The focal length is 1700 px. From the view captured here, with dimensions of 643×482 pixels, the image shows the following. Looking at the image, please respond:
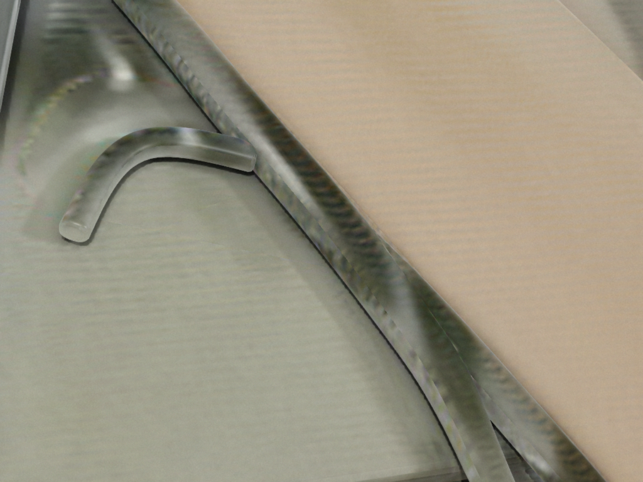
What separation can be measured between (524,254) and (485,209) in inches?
0.83

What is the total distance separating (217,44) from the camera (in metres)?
0.59

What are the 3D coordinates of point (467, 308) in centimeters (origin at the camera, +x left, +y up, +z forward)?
(-4.6, -2.1, 54.2)

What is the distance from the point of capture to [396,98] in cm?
59.1

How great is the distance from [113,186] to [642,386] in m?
0.18

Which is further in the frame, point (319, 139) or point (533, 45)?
point (533, 45)

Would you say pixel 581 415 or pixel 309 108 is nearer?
pixel 581 415

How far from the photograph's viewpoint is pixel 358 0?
2.022 ft

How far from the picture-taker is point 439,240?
0.56 metres

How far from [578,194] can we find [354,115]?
0.264 feet

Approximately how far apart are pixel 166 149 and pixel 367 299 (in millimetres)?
83

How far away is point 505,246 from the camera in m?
0.56

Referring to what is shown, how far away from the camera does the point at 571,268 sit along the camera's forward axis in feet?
1.83

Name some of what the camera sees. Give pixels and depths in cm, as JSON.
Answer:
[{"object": "thin grey-green strips", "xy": [335, 227], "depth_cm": 53.9}]

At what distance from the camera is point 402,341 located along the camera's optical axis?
1.709 ft

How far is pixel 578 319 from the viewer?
21.50 inches

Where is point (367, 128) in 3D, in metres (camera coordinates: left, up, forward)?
(-0.016, 0.038, 0.581)

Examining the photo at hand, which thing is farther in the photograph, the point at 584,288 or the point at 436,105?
the point at 436,105
